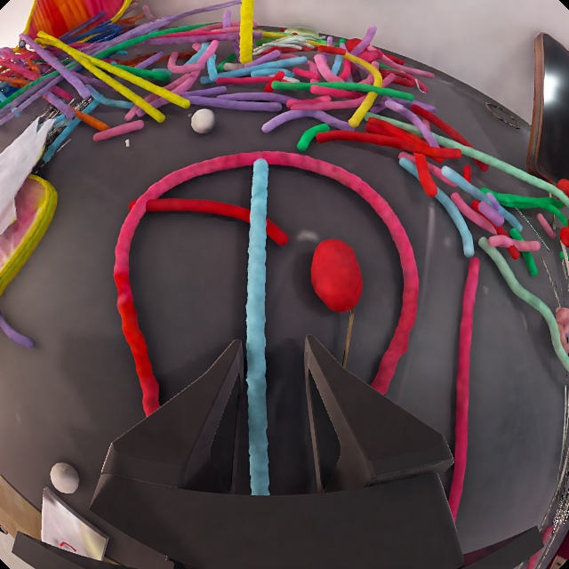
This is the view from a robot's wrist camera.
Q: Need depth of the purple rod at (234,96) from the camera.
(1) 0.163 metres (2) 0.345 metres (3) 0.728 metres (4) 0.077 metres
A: 1
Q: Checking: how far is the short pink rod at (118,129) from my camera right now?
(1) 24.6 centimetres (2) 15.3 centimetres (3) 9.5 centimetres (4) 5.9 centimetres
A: 2
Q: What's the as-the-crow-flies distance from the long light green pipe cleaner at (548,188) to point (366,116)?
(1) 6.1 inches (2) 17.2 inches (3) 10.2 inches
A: 1
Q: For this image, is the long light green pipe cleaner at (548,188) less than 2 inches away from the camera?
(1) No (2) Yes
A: 1
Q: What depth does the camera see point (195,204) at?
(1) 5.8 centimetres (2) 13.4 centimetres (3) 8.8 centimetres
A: 2
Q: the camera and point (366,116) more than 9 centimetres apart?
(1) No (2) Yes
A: 2
